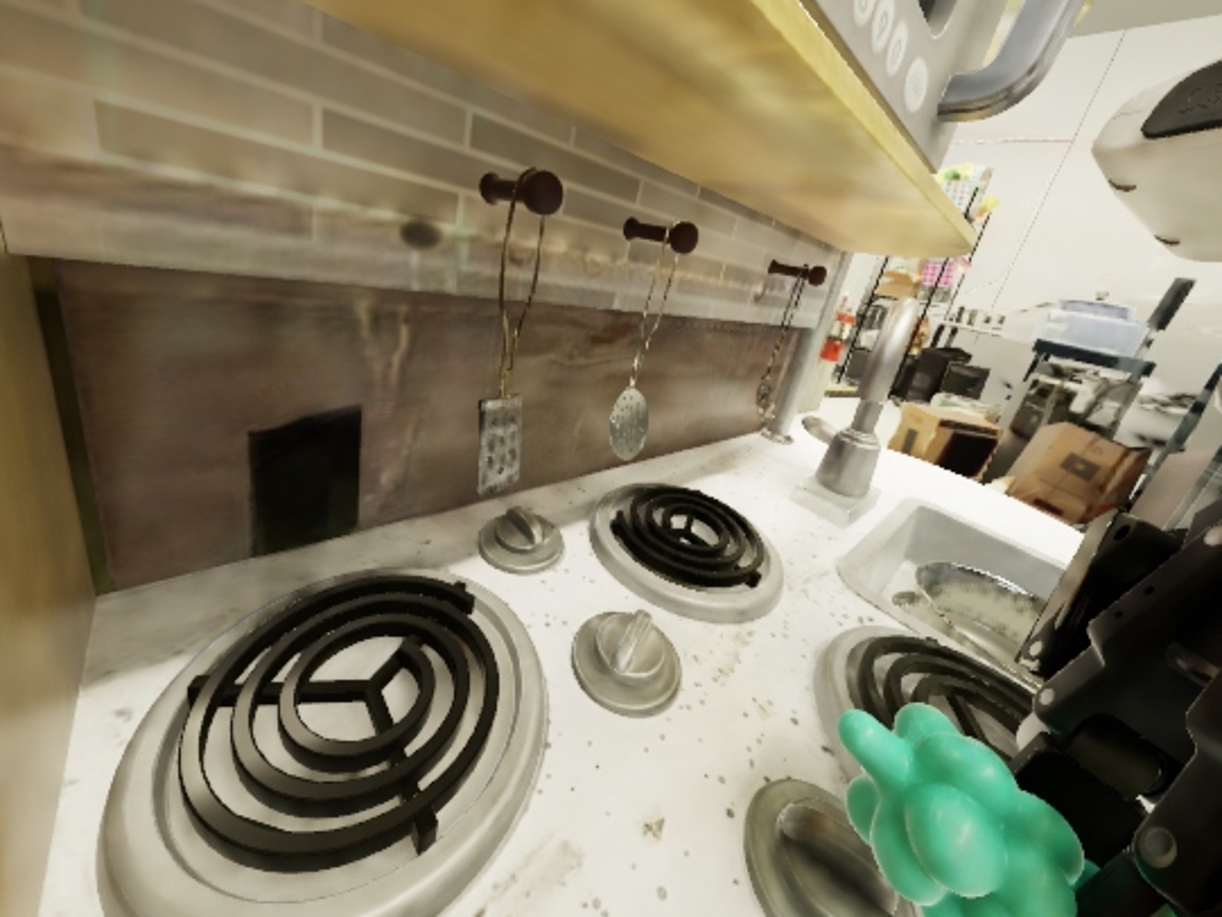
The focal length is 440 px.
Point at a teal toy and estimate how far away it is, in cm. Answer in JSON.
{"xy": [956, 863], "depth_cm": 8.7}
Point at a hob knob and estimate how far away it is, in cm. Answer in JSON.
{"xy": [520, 529], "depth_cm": 26.3}
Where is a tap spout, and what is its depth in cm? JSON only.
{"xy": [870, 405], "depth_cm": 38.3}
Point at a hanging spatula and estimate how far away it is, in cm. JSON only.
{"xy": [500, 482], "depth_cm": 22.4}
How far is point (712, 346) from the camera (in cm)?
42.8
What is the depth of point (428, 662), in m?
0.169
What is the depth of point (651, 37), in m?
0.117
